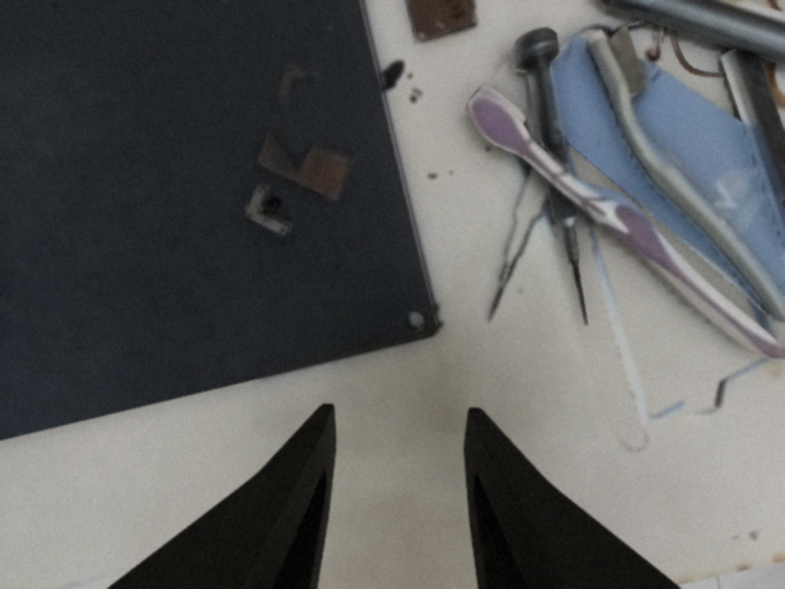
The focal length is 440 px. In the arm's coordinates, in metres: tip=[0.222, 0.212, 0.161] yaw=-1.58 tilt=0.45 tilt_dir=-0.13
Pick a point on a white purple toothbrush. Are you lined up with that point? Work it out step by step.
White purple toothbrush: at (672, 266)
Where the gripper would land: (387, 354)
Gap right in the picture ≈ 0.123 m
Gap up in the picture ≈ 0.043 m
Picture right, in the arm's axes = (cos(yaw), sin(yaw)) = (cos(-1.58), sin(-1.58)) = (-0.009, -1.000)
Picture up, in the arm's axes = (-sin(yaw), cos(yaw)) = (1.000, -0.009)
Move = gap right × picture right + gap up × picture up = 0.123 × (-0.009, -1.000) + 0.043 × (1.000, -0.009) = (0.042, -0.123) m
Goal = tip + move = (0.222, 0.212) + (0.042, -0.123) = (0.264, 0.089) m
Length of the move = √(0.042² + (-0.123)²) = 0.130 m
Lined up (within 0.02 m)? 0.130 ≥ 0.02, so no
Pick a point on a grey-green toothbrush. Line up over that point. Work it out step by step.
Grey-green toothbrush: at (606, 52)
Where the gripper would land: (387, 354)
Gap right in the picture ≈ 0.090 m
Gap up in the picture ≈ 0.134 m
Picture right, in the arm's axes = (cos(yaw), sin(yaw)) = (cos(-1.58), sin(-1.58)) = (-0.009, -1.000)
Picture up, in the arm's axes = (-sin(yaw), cos(yaw)) = (1.000, -0.009)
Move = gap right × picture right + gap up × picture up = 0.090 × (-0.009, -1.000) + 0.134 × (1.000, -0.009) = (0.133, -0.091) m
Goal = tip + move = (0.222, 0.212) + (0.133, -0.091) = (0.355, 0.121) m
Length of the move = √(0.133² + (-0.091)²) = 0.161 m
Lined up before moving (within 0.02 m)? 0.161 ≥ 0.02, so no
